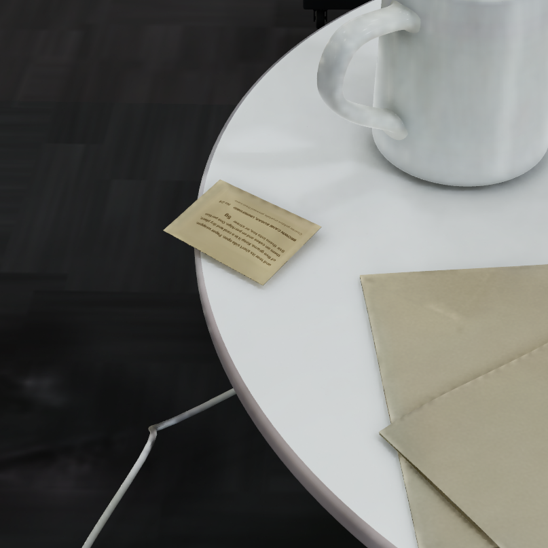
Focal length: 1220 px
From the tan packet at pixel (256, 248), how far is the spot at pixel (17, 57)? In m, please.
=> 1.64
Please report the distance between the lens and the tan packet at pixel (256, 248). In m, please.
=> 0.59
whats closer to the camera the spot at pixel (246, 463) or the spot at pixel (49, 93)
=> spot at pixel (246, 463)
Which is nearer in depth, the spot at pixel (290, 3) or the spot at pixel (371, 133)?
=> spot at pixel (371, 133)
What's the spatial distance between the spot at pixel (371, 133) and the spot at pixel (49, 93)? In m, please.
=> 1.45
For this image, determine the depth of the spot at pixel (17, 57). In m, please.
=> 2.13
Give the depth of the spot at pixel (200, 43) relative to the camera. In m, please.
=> 2.16
